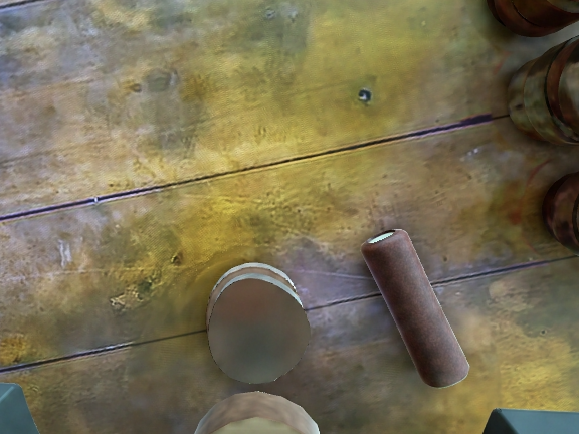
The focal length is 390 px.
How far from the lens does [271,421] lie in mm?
126

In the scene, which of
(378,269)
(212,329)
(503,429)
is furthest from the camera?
(378,269)

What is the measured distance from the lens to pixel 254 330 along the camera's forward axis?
238 millimetres

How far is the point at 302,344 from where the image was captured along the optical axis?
242 millimetres

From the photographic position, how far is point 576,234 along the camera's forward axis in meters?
0.255

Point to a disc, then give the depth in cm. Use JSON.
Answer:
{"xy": [258, 311], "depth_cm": 23.8}

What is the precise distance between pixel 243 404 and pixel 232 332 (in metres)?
0.104

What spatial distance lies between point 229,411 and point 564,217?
240 mm

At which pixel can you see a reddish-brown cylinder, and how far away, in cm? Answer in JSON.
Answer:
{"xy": [395, 262], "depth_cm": 25.3}

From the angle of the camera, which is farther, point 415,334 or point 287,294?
point 415,334

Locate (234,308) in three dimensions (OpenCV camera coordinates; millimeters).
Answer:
(-34, 57, 237)

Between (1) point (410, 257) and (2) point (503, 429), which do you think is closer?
(2) point (503, 429)

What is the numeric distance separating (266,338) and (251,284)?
3.5 centimetres

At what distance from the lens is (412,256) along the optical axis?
10.10 inches

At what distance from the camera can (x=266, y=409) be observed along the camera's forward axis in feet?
0.432

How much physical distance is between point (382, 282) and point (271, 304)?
0.075m

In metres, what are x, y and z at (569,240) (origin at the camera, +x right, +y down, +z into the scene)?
(0.176, 0.015, 0.262)

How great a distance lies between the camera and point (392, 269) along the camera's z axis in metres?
0.254

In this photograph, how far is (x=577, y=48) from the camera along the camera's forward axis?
22.6 centimetres
